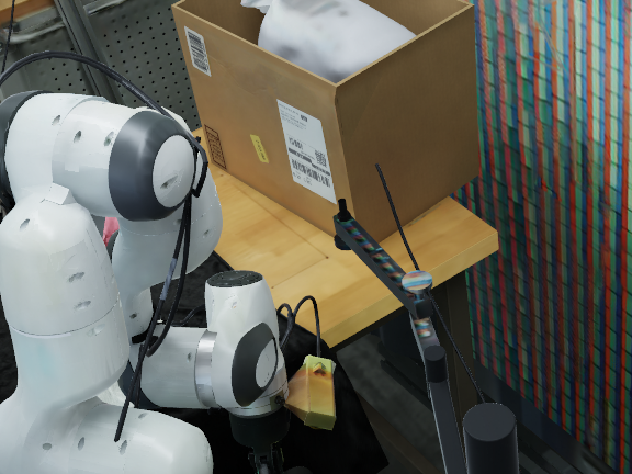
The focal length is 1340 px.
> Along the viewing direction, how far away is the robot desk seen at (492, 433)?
83 cm
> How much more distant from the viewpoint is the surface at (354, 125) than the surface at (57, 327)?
66 cm
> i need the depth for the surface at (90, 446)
135 cm
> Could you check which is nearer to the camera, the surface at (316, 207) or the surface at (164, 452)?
the surface at (164, 452)
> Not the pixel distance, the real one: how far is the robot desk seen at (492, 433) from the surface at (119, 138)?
54 cm
